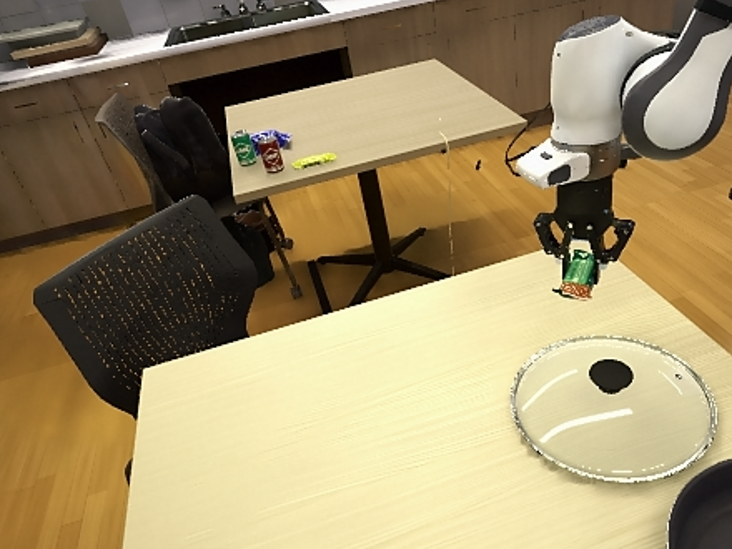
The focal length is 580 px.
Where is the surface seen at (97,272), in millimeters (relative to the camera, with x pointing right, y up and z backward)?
(-535, 3, -1210)

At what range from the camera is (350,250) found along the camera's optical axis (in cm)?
273.6

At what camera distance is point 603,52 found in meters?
0.643

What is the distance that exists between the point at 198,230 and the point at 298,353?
47.7 centimetres

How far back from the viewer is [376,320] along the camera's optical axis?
1.069 m

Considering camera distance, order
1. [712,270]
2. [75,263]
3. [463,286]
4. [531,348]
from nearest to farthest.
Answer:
[531,348]
[463,286]
[75,263]
[712,270]

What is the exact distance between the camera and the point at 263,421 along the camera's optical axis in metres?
0.911

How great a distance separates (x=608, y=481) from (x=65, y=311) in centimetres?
99.6

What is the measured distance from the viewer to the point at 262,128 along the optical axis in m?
2.155

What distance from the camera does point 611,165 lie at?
0.715 meters

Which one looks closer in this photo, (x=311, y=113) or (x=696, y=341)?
(x=696, y=341)

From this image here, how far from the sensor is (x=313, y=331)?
1.077 metres

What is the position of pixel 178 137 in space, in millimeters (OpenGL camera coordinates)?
(-641, 471, -2089)

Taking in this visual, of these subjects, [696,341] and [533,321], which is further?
[533,321]

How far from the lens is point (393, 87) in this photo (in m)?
2.301

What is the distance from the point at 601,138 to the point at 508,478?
1.460ft

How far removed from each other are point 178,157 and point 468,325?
1.456 metres
